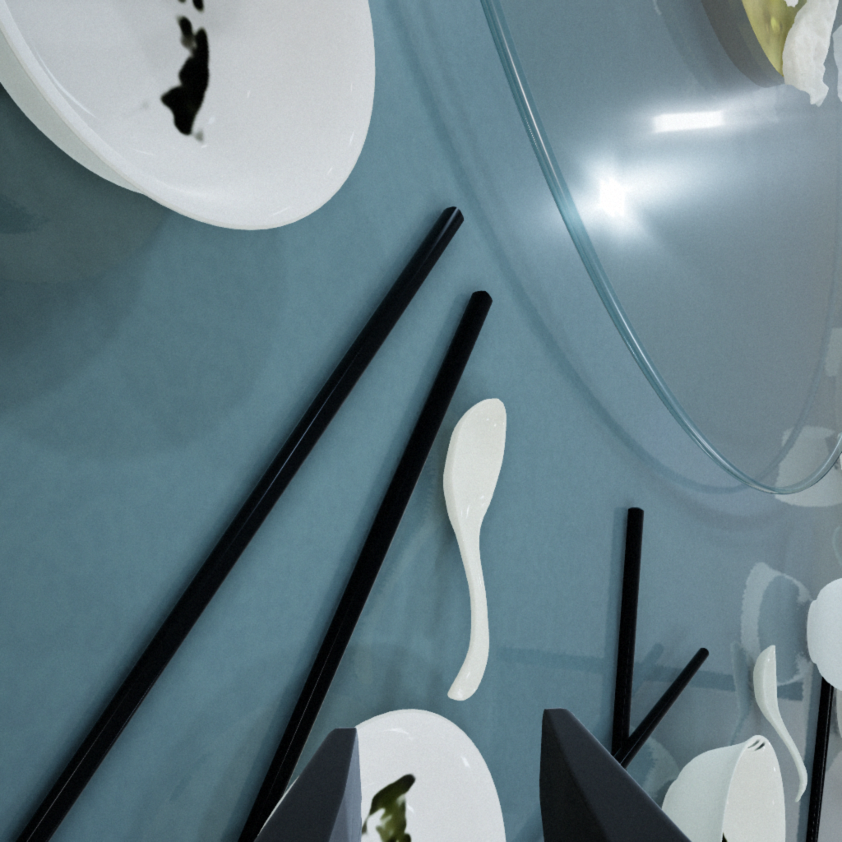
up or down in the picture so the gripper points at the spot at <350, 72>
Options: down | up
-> up
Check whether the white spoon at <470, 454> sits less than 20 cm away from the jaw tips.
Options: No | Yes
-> No
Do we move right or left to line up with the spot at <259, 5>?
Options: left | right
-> left
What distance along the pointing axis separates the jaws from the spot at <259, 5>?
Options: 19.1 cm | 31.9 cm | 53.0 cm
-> 19.1 cm
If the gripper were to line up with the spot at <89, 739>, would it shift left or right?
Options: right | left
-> left
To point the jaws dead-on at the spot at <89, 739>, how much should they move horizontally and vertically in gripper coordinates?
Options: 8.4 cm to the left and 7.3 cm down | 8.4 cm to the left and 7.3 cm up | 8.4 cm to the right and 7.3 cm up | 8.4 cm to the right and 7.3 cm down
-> 8.4 cm to the left and 7.3 cm down
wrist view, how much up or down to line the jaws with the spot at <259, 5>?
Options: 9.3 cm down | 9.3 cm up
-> 9.3 cm up
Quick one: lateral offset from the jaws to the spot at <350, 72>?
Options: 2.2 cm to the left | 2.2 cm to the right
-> 2.2 cm to the left
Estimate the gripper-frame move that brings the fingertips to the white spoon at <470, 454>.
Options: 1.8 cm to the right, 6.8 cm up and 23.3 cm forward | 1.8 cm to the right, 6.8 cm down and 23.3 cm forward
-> 1.8 cm to the right, 6.8 cm down and 23.3 cm forward
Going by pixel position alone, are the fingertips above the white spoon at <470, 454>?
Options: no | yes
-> no
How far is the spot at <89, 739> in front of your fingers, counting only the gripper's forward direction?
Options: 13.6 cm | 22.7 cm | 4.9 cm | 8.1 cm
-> 8.1 cm
